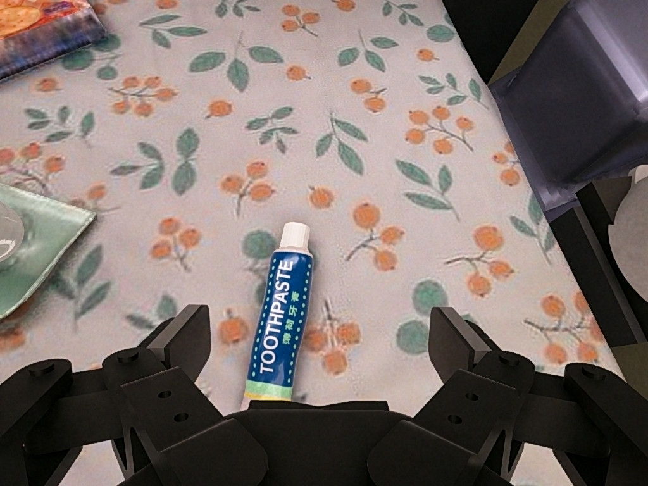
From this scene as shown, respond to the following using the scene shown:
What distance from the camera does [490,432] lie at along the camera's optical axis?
6.5 centimetres

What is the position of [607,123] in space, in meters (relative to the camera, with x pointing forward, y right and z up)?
(0.454, 0.347, 0.146)

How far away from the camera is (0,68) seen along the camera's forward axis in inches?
15.39

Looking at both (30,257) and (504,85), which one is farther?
(504,85)

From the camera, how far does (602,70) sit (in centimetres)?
44.7

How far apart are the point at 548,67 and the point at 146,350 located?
62.3 cm

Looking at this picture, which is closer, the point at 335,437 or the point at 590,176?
the point at 335,437

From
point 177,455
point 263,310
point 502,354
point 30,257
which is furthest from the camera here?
point 30,257

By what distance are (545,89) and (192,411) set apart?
63.3 centimetres

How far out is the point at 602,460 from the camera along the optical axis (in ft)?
0.30

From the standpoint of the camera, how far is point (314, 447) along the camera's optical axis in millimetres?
69

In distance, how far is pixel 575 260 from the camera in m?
0.39

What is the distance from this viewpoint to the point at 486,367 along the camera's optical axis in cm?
9.5

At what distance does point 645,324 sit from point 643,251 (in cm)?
6.9

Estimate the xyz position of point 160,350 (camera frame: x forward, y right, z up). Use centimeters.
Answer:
(10.5, -4.7, -3.0)

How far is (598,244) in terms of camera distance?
370 mm
